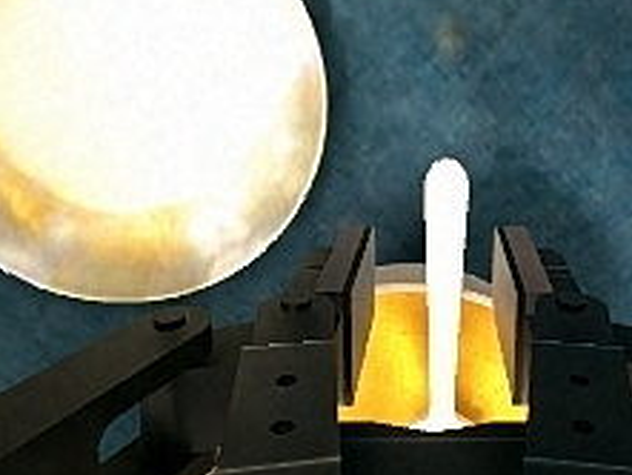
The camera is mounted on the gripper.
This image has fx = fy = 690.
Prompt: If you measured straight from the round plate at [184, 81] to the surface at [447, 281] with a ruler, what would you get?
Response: About 4.4 in

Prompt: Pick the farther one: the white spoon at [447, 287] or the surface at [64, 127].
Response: The surface at [64, 127]

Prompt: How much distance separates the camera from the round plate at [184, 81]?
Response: About 9.3 in

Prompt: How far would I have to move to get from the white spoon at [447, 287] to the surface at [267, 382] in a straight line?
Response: About 4.2 in

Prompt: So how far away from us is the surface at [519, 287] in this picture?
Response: About 4.8 in

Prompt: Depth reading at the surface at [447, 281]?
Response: About 7.3 in

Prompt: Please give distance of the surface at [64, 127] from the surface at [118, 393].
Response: About 6.6 in

